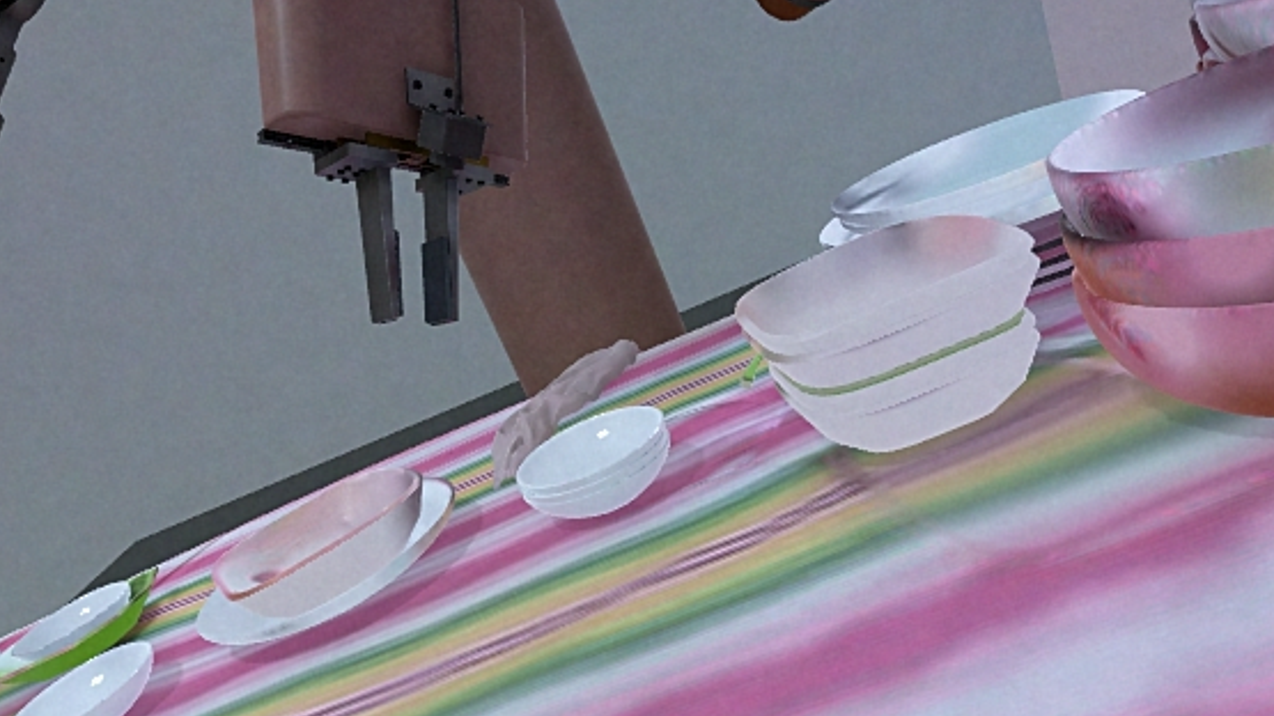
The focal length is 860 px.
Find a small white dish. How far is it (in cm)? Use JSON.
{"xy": [586, 446], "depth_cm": 45.3}
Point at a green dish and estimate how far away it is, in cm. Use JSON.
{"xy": [83, 652], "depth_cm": 53.3}
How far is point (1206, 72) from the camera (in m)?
0.30
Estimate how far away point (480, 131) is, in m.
0.41
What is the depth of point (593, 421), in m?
0.46
